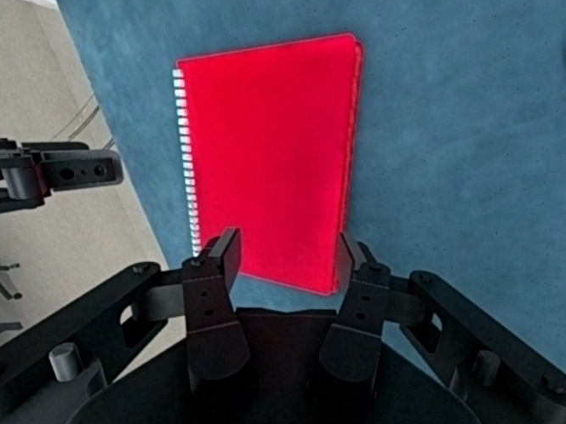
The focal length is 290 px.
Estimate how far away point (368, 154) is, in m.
0.234
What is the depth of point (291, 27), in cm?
22.6
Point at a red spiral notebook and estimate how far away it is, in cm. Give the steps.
Position in the image: (279, 177)
Edge pixels: (245, 274), (269, 46)
Size in the image = sqrt((269 - 245)^2 + (274 - 46)^2) = 229 px
True size: about 21.3 cm
Depth = focal length * true size / size in the image = 290 * 21.3 / 229 = 27.0 cm
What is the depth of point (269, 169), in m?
0.262
